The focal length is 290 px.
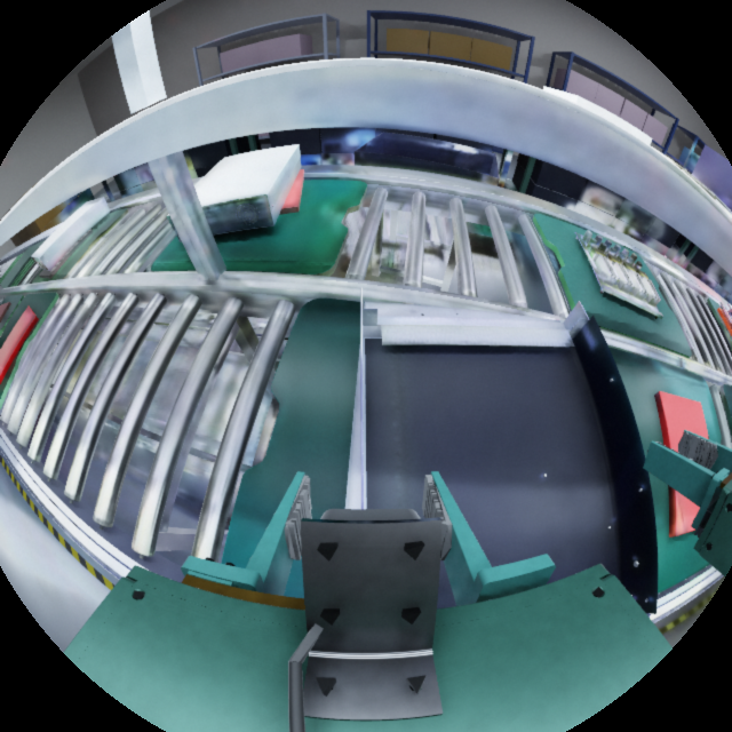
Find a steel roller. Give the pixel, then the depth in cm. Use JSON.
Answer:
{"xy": [243, 410], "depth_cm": 38.8}

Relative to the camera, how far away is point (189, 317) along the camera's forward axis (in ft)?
1.643

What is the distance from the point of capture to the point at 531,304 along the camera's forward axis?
1516 millimetres

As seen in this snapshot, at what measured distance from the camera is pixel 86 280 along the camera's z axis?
0.542 m

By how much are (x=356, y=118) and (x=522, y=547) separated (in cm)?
36.7

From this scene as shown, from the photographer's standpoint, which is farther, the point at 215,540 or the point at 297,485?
the point at 215,540

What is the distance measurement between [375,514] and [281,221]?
0.701 m

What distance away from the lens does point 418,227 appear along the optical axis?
2.037 feet

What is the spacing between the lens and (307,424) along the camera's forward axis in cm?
35.9

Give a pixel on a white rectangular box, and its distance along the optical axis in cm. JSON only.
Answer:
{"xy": [246, 205], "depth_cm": 51.9}

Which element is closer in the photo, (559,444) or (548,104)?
(548,104)

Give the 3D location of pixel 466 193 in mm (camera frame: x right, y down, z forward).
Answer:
(295, -508, 708)

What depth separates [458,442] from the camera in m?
0.242

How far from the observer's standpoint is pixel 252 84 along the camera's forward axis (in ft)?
0.419

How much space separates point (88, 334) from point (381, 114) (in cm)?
80.0

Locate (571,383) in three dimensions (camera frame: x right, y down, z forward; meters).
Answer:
(0.235, 0.020, 0.270)

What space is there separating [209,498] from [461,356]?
363 millimetres

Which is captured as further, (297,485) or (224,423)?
(224,423)

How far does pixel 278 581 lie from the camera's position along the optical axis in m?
0.083
